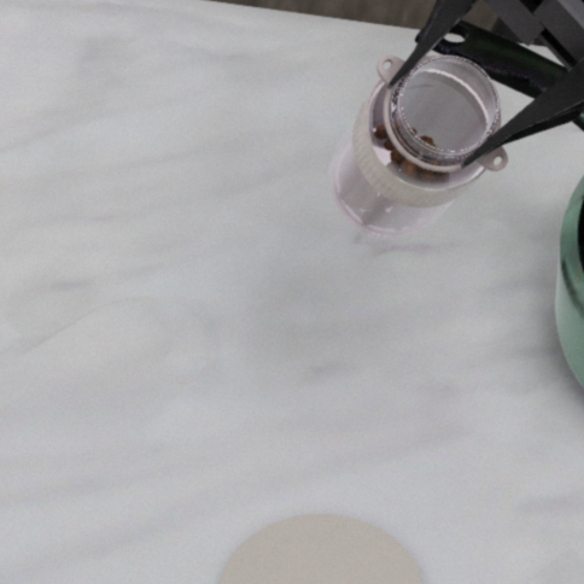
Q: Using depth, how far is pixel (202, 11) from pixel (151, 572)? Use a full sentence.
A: distance from pixel (202, 11) to pixel (151, 572) is roughly 0.49m
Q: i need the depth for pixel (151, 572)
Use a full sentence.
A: Pixel (151, 572) is at a depth of 2.95m.
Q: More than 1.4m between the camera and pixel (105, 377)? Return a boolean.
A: True
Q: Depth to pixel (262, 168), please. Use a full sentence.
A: Pixel (262, 168) sits 3.17m from the camera.
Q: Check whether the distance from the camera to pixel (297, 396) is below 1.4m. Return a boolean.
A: False
